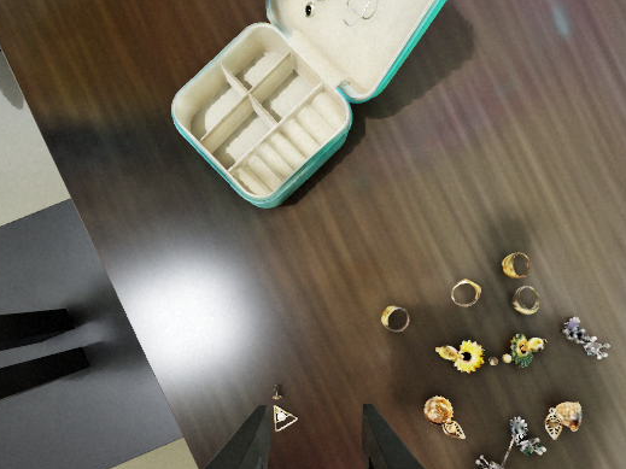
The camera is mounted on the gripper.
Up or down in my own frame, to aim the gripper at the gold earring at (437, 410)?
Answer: Down.
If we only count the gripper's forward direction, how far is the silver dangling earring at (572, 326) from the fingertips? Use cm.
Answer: 12.4 cm.
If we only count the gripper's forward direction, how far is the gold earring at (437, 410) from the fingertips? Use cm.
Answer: 10.5 cm.
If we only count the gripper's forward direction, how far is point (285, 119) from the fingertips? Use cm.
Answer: 16.5 cm.
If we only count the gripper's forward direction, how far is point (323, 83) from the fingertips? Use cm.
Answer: 17.5 cm.
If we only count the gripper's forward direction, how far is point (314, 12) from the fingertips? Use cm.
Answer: 18.7 cm.
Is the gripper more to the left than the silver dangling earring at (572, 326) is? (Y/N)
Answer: Y.
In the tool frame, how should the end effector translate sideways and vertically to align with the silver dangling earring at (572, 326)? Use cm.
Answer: Right by 18.9 cm / down by 4.3 cm.
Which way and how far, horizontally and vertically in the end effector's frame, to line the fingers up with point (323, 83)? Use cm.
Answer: Right by 0.5 cm / up by 12.0 cm.
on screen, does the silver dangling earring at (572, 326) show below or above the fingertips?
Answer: Above.
